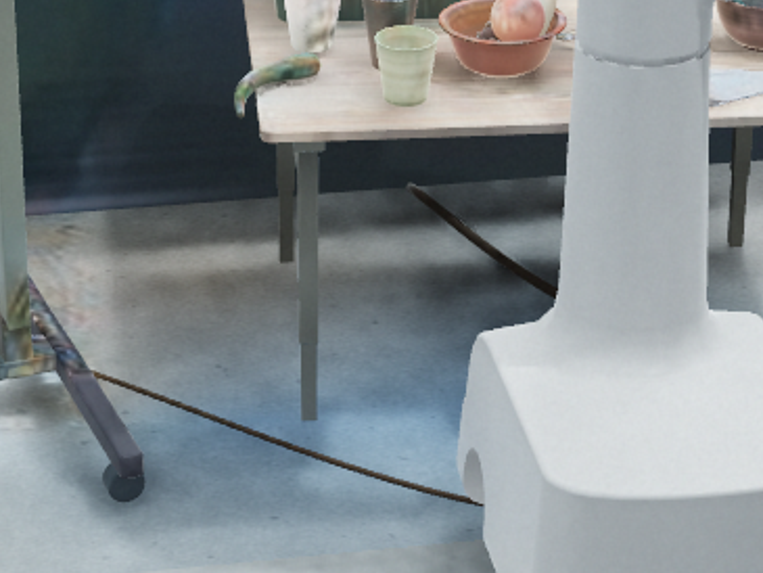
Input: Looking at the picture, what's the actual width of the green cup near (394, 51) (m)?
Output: Around 0.07 metres.
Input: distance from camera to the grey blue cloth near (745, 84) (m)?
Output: Around 3.99 metres.
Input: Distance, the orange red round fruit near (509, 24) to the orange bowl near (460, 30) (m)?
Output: Around 0.13 metres.
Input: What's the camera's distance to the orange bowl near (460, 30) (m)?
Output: Around 4.08 metres.
